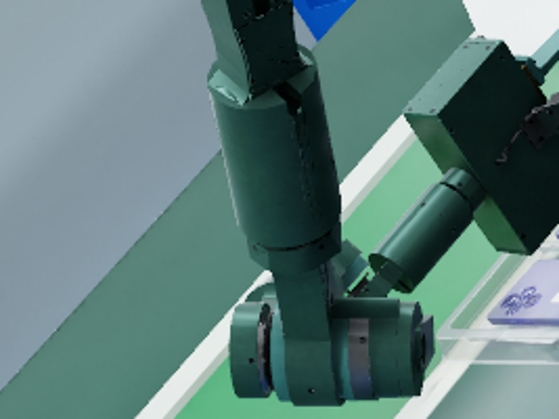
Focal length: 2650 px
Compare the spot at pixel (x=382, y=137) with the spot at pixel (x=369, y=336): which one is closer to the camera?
The spot at pixel (x=369, y=336)
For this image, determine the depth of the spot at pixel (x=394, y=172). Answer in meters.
2.89 meters
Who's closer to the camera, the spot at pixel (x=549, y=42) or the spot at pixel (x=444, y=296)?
The spot at pixel (x=549, y=42)
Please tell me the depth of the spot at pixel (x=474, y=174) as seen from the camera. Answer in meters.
2.03 meters
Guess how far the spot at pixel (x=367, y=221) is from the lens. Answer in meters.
2.83 meters
